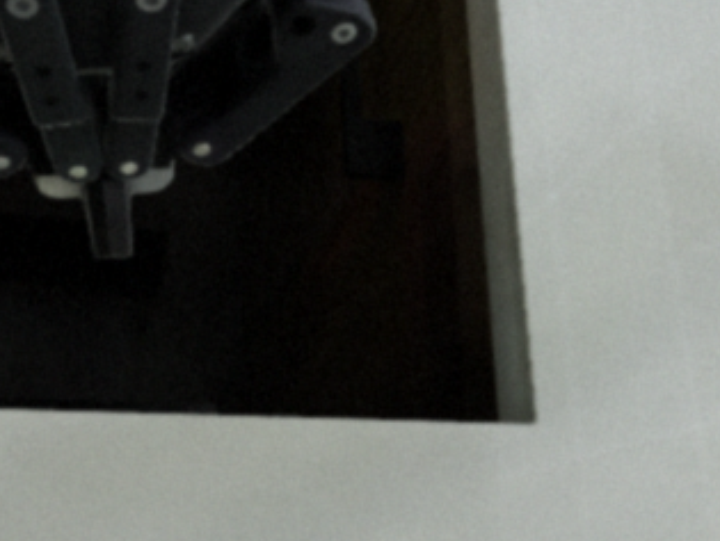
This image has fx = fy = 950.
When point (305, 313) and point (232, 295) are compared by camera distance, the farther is point (232, 295).
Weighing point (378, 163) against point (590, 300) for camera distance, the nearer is point (590, 300).
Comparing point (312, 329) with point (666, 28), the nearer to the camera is point (666, 28).
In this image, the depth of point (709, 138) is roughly 18.0 inches.
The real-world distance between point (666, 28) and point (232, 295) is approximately 34.6 inches.
